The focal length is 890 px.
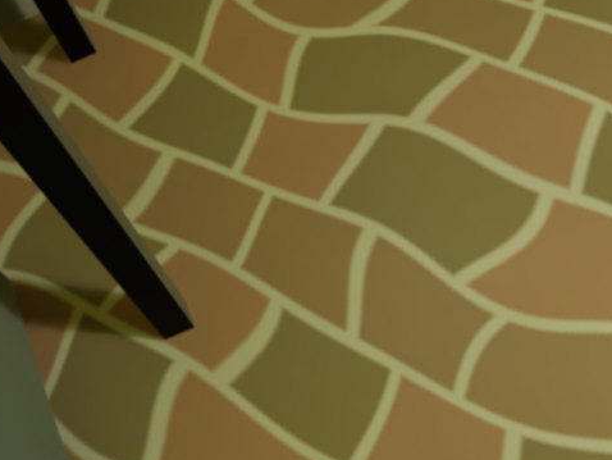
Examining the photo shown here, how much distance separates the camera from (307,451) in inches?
39.26

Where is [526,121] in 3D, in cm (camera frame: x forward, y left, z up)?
(115.4, -27.5, 13.5)

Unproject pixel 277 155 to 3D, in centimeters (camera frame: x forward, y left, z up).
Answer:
(119.0, 3.9, 9.7)

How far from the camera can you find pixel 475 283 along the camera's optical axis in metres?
1.061

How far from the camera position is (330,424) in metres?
1.008

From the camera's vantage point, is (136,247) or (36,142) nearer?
(36,142)

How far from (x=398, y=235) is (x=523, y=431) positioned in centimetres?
27.8

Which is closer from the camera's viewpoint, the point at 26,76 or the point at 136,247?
the point at 26,76

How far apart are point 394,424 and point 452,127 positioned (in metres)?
0.396

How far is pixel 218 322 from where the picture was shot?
1.090 meters

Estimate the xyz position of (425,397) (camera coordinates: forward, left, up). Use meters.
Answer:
(1.006, -0.134, -0.189)

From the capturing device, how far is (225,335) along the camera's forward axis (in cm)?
108.0

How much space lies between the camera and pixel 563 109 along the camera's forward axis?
1153mm

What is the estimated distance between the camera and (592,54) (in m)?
1.184

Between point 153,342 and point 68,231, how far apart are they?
213 mm

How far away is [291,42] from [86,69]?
12.00 inches

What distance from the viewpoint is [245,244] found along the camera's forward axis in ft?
3.724

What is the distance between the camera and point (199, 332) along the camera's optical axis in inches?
42.80

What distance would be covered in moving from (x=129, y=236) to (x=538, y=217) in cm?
49.5

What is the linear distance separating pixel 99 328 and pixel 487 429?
1.596 feet
